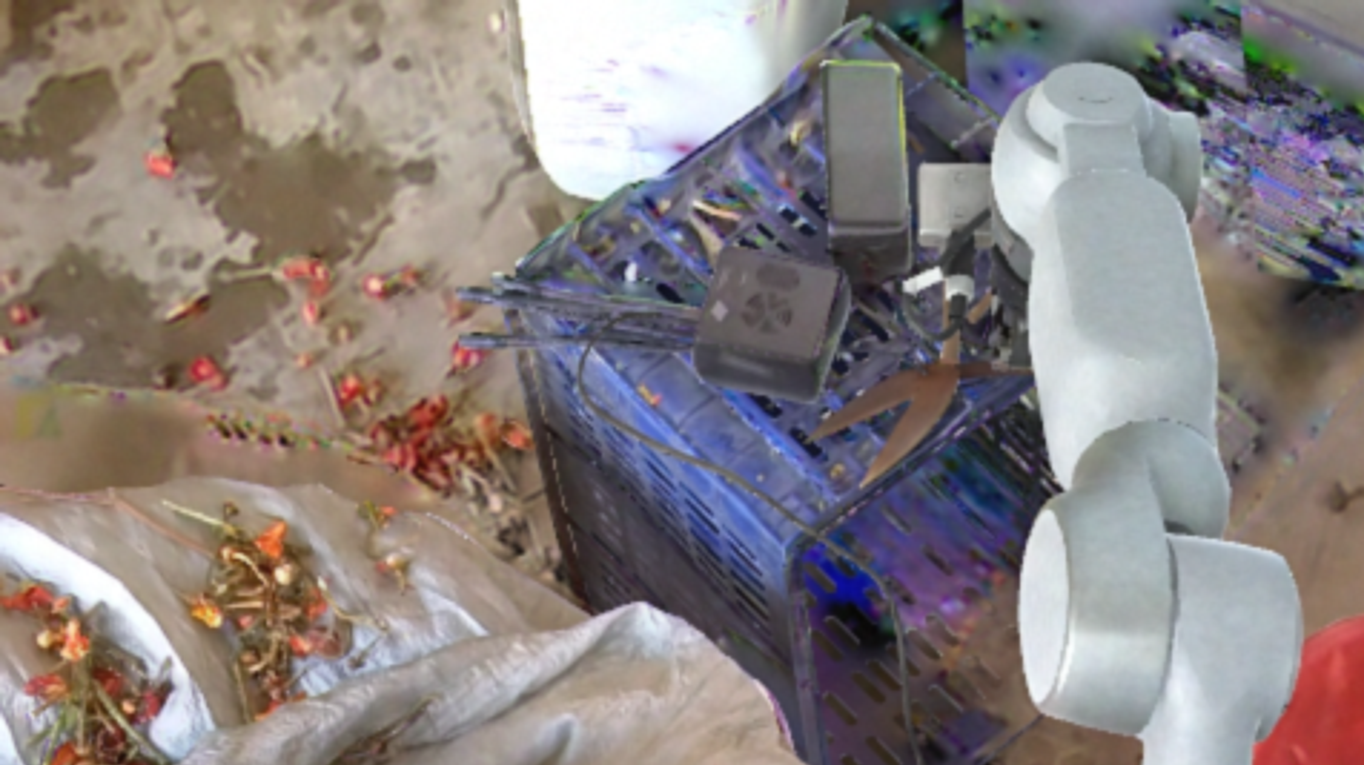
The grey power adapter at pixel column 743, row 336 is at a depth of 2.26 m.
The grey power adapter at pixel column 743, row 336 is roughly 0.08 m across.
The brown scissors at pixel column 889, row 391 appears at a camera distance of 2.28 m.
